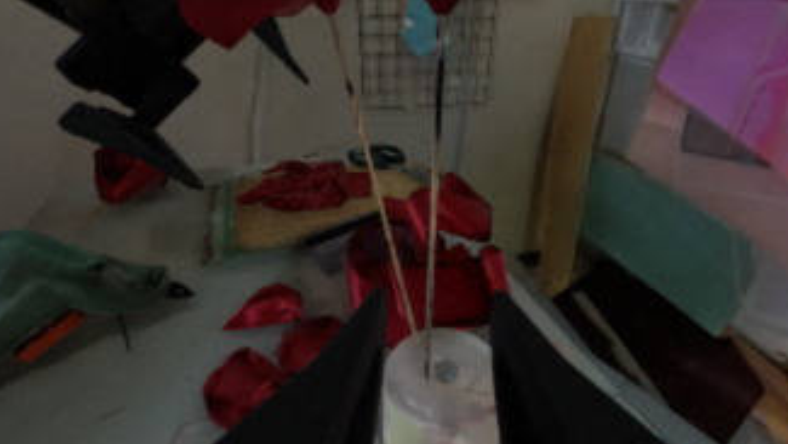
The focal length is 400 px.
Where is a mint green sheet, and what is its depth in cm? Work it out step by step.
Position in the image: (646, 229)
Edges: (589, 197), (737, 293)
Size in the image = √((737 - 589)² + (293 - 197)²) = 176 px
Actual size ≈ 47.4 cm
Distance = focal length · actual size / size in the image = 400 · 47.4 / 176 = 107.7 cm
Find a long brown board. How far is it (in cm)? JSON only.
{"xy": [583, 54], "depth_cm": 106.2}
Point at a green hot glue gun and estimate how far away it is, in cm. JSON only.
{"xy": [81, 277], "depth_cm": 22.9}
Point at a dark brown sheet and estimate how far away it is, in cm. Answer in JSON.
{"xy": [653, 348], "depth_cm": 113.3}
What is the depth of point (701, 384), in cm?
103.9
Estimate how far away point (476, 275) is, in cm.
22.2
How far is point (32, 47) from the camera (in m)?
0.774
